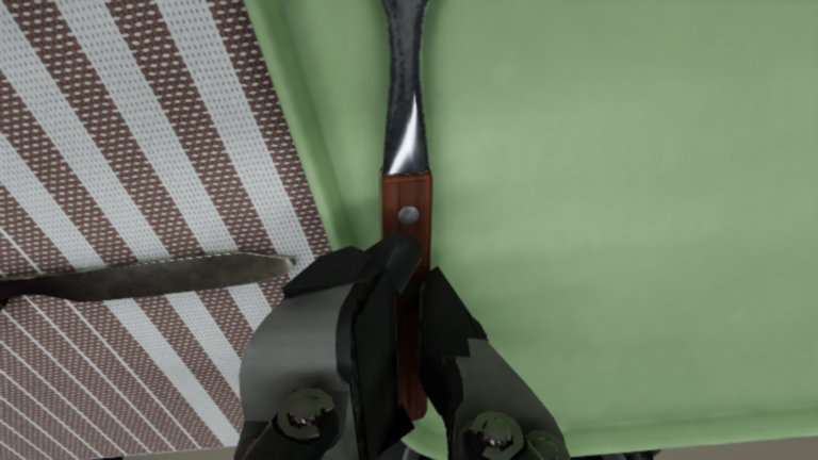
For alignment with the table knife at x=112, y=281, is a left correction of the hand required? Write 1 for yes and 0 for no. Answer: 1
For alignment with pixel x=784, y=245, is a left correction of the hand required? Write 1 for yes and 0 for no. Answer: 0
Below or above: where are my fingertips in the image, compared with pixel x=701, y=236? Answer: below
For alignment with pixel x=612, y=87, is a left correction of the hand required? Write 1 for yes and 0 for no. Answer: 0
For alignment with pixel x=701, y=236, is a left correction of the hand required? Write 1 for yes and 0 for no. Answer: 0
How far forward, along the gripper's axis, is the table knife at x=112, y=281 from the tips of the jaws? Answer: 16 mm
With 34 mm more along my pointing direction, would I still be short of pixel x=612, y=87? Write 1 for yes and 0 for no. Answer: 0
